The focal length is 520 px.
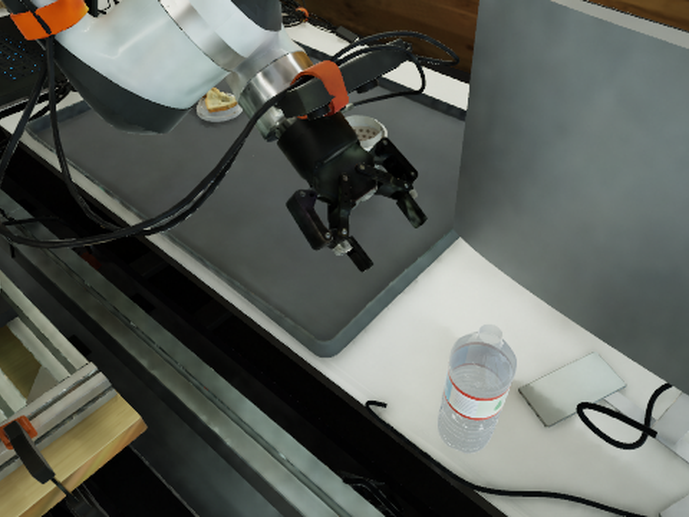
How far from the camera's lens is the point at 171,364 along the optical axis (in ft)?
2.84

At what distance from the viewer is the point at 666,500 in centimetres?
54.3

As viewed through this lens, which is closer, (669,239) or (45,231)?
(669,239)

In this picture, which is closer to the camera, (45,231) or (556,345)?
(556,345)

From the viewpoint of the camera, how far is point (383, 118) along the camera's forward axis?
42.64 inches

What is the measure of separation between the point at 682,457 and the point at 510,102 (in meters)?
0.45

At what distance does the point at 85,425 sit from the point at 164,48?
0.46 metres

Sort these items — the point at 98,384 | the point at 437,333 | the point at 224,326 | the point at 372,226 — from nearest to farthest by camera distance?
1. the point at 98,384
2. the point at 437,333
3. the point at 372,226
4. the point at 224,326

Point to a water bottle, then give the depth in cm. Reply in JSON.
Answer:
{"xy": [485, 361], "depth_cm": 47.5}

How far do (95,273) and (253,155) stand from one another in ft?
1.18

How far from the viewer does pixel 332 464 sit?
884 mm

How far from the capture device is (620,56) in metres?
0.39

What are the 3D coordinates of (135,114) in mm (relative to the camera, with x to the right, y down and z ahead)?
(-176, -122, 460)

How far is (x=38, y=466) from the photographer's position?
54.6 cm

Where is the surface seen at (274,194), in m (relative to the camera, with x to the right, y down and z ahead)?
(-0.119, -0.111, 0.922)

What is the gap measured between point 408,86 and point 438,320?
65.8 centimetres

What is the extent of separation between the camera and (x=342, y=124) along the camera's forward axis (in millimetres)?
532

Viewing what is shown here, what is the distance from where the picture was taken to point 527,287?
2.029ft
